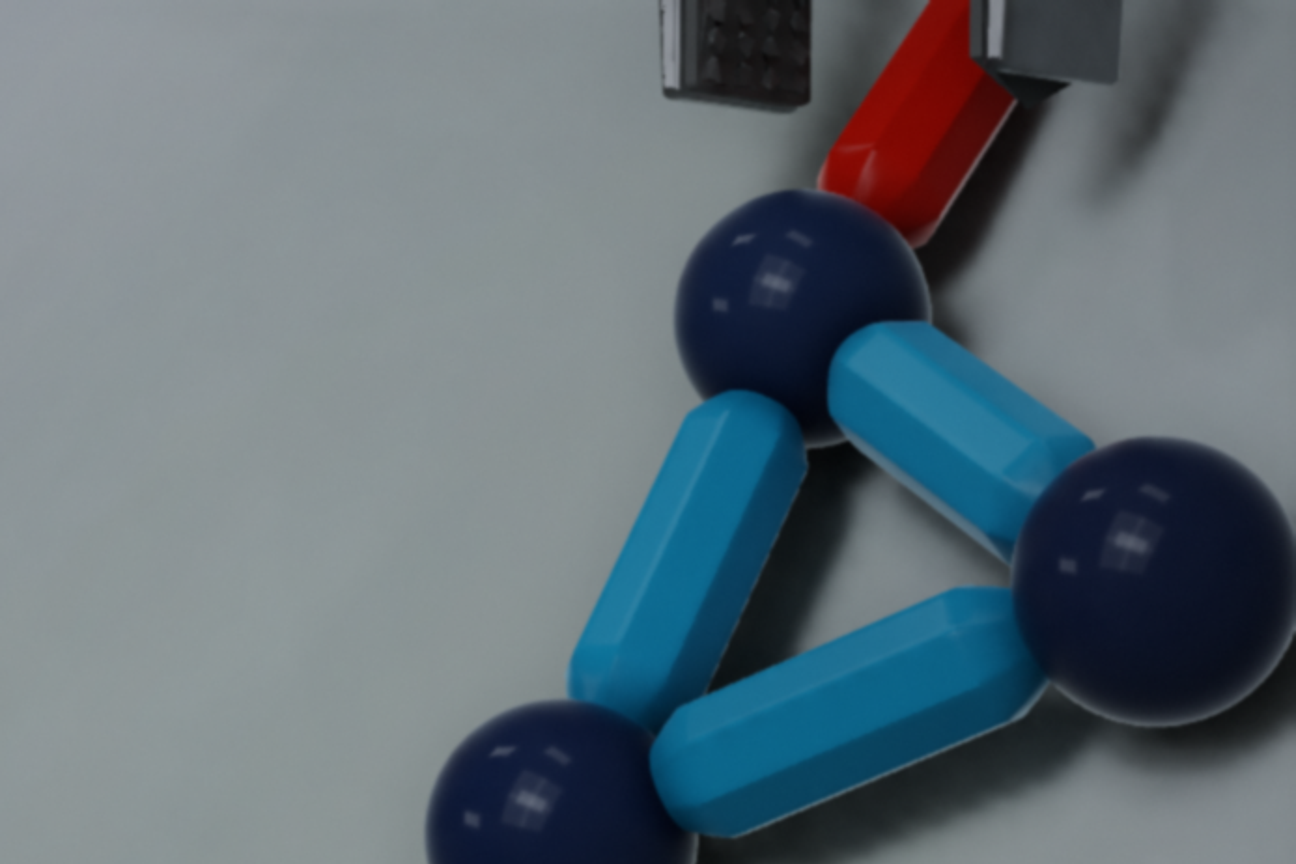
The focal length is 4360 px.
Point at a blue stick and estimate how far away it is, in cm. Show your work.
Pixel: (930, 445)
Edge pixels: (904, 484), (989, 367)
Apparent span = √((989 − 904)² + (484 − 367)²) = 145 px
Actual span ≈ 1.8 cm
Distance = focal length × actual span / apparent span = 4360 × 1.8 / 145 = 54.1 cm
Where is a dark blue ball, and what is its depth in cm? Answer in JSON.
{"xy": [549, 812], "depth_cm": 52.3}
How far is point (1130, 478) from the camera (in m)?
0.497
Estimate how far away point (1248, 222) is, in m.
0.563
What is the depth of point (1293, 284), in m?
0.552
